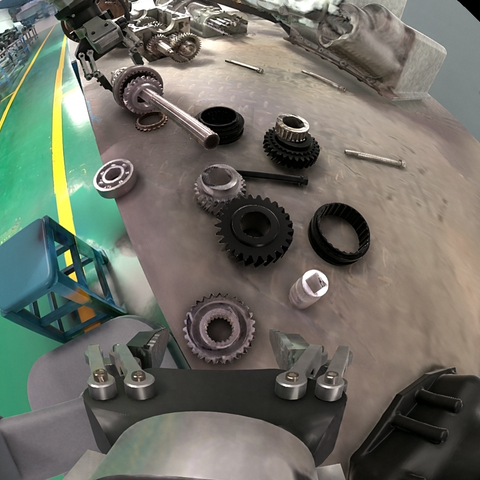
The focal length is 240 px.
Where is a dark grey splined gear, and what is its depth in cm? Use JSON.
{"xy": [243, 329], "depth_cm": 19.1}
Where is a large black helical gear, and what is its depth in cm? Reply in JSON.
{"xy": [267, 217], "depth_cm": 21.0}
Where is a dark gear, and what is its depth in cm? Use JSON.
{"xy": [300, 158], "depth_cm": 25.1}
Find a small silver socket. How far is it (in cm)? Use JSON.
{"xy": [311, 280], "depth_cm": 19.8}
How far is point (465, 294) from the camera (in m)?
0.210
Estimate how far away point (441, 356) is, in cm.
18.3
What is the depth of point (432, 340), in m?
0.191
